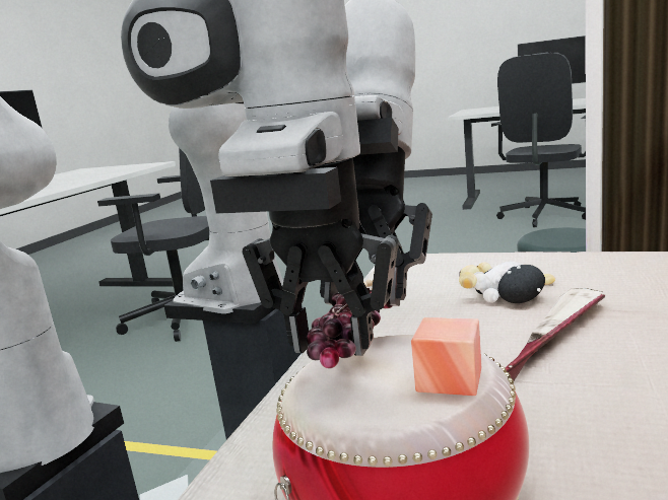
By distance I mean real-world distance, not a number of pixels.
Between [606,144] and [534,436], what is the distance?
99.5 cm

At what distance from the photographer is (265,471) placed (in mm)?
641

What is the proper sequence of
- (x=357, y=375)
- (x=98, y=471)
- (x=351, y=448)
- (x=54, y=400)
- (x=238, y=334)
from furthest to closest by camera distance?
(x=238, y=334) → (x=98, y=471) → (x=54, y=400) → (x=357, y=375) → (x=351, y=448)

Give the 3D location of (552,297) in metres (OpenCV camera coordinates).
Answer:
(0.379, 0.083, 1.011)

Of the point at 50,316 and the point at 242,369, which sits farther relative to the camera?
the point at 242,369

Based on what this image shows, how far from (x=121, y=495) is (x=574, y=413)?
57.3 centimetres

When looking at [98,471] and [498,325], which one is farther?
[498,325]

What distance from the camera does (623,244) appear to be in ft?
4.679

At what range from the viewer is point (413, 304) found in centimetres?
105.9

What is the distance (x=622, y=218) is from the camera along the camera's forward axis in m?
1.412

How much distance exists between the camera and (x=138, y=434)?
6.682 ft

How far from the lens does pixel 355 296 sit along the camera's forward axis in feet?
1.629

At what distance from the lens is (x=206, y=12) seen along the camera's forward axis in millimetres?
426

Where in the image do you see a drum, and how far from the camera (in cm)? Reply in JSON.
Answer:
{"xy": [365, 499], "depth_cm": 44.7}

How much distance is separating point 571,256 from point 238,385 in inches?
28.56

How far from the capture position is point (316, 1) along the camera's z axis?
0.423 metres

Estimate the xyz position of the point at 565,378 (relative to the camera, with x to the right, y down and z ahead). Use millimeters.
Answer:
(298, 165, 746)

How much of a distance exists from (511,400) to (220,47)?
365 millimetres

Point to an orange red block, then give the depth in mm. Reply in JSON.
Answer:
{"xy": [438, 340], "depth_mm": 486}
